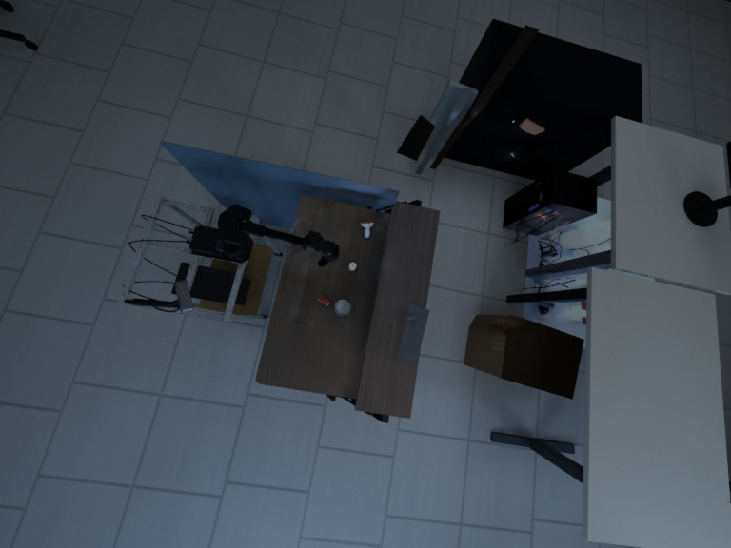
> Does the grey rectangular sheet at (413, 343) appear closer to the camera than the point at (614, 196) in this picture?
yes
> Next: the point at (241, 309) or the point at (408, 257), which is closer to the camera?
the point at (408, 257)
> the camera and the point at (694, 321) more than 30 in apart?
yes
